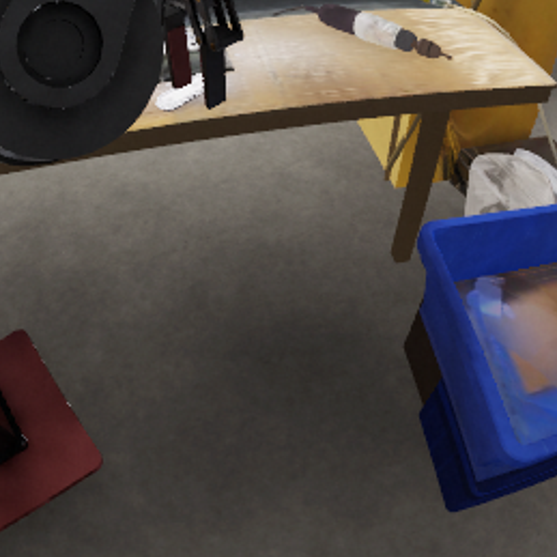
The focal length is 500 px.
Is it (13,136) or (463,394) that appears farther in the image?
(463,394)

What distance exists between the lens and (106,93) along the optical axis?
130mm

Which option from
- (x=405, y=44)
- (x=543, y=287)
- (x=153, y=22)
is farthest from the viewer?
(x=543, y=287)

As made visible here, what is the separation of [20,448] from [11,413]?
0.323ft

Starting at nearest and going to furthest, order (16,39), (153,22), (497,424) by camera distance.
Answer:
(16,39)
(153,22)
(497,424)

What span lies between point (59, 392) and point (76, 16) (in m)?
1.185

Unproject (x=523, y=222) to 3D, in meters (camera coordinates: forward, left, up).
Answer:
(0.760, -0.407, 0.083)

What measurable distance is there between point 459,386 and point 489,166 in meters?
0.768

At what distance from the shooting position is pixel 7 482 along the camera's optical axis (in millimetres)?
985

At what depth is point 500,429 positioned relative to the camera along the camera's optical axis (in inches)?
21.45

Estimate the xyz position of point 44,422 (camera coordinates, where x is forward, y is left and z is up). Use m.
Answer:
(1.086, 0.554, -0.361)

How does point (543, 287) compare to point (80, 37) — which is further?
point (543, 287)

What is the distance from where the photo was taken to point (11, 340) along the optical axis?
1219 millimetres

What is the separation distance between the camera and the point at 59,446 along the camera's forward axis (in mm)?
1053

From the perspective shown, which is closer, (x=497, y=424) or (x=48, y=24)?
(x=48, y=24)

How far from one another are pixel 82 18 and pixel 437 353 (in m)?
0.795

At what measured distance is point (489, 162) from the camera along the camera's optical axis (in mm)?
1272

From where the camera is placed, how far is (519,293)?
0.808 m

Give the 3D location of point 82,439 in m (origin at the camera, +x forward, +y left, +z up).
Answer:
(1.068, 0.445, -0.386)

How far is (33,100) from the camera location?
0.115 meters

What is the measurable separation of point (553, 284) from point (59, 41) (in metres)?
0.899

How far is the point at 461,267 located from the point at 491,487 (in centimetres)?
41.2

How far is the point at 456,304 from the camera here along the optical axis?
65.4cm
